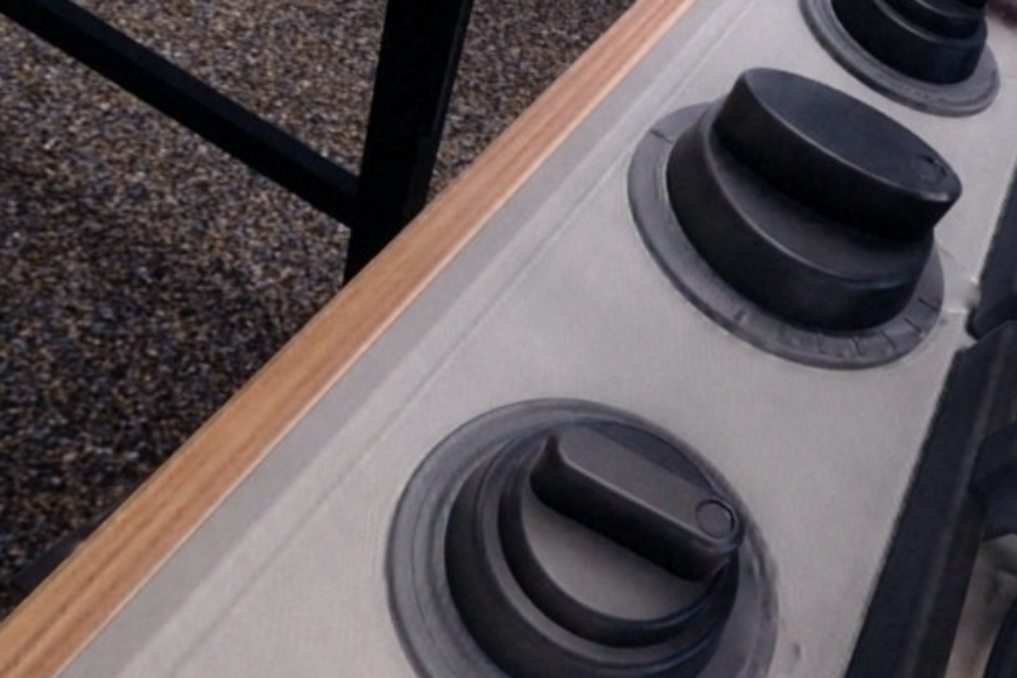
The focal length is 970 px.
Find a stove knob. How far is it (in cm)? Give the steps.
Location: (782, 224)
Endpoints: (678, 137), (927, 262)
Size in the image = sqrt((927 - 678)^2 + (262 - 137)^2) = 279 px
Actual size ≈ 4.5 cm
Distance = focal length * actual size / size in the image = 970 * 4.5 / 279 = 15.6 cm
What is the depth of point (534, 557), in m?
0.101
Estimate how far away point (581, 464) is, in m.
0.099
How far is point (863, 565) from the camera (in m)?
0.133
